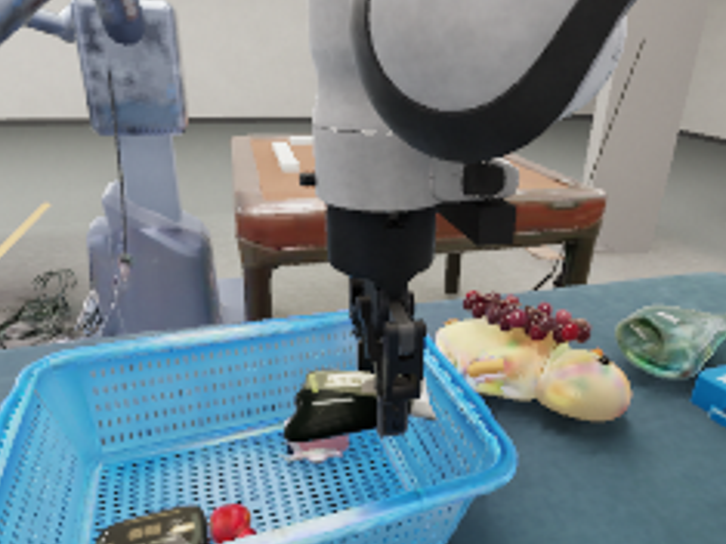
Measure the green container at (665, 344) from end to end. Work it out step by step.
Physical size ≈ 12.8 cm
Opposite edges: (615, 336), (715, 347)
Size in pixels = √((715 - 615)² + (347 - 336)²) = 101 px
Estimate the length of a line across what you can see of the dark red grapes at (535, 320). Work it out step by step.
Physical size ≈ 14.4 cm
Opposite edges: (463, 303), (589, 334)
Size in pixels = √((589 - 463)² + (334 - 303)²) = 130 px
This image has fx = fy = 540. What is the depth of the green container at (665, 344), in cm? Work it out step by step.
Distance = focal length · physical size / size in pixels = 540 · 12.8 / 101 = 68.4 cm
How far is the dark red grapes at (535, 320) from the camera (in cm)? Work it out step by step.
Distance = focal length · physical size / size in pixels = 540 · 14.4 / 130 = 59.8 cm
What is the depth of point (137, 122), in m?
1.44
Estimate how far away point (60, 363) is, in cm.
46.8
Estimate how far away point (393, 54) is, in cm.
19.2
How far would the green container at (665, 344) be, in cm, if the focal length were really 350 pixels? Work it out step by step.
Distance = focal length · physical size / size in pixels = 350 · 12.8 / 101 = 44.4 cm
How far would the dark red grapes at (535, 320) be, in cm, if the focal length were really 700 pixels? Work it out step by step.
Distance = focal length · physical size / size in pixels = 700 · 14.4 / 130 = 77.5 cm
